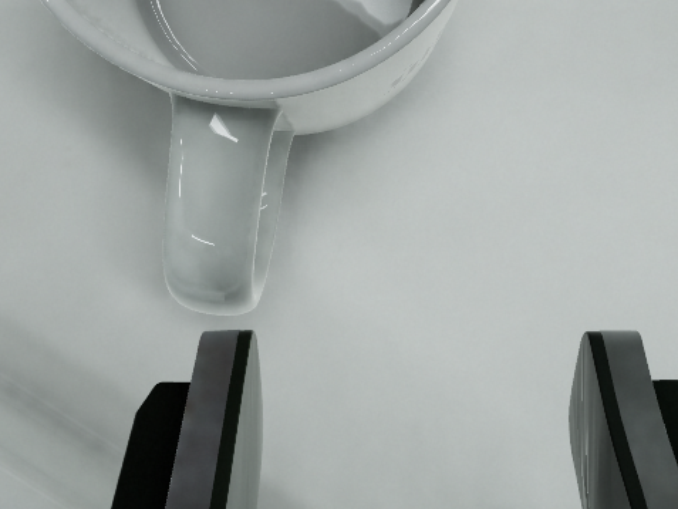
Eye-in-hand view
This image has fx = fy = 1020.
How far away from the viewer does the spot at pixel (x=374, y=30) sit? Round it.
25 cm
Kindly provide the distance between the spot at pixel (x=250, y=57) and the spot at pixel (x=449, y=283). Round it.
7 cm
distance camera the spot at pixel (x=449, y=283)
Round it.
25 cm
